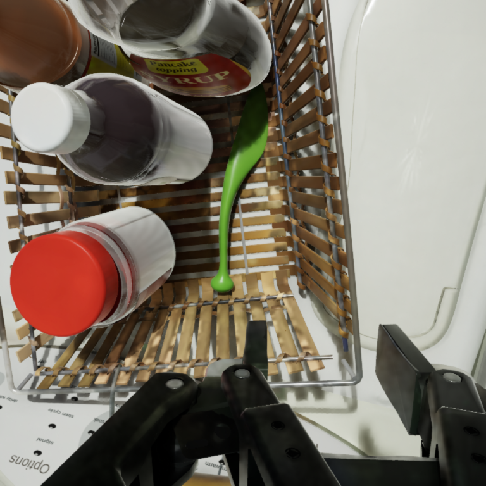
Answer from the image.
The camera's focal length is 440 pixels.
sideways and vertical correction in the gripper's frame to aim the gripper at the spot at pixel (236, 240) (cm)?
left by 4.1, then down by 1.2
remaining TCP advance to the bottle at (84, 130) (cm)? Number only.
4.9
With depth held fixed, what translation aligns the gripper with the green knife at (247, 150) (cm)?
left by 3.2, then up by 6.4
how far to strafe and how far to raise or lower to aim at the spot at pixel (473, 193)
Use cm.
right by 14.1, then up by 3.3
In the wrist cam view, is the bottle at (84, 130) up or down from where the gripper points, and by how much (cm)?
up by 7.9
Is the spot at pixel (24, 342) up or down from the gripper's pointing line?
down
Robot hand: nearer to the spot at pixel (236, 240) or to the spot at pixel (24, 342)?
spot at pixel (236, 240)
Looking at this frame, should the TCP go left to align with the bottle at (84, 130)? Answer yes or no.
yes
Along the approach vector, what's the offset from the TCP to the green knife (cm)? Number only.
20.7
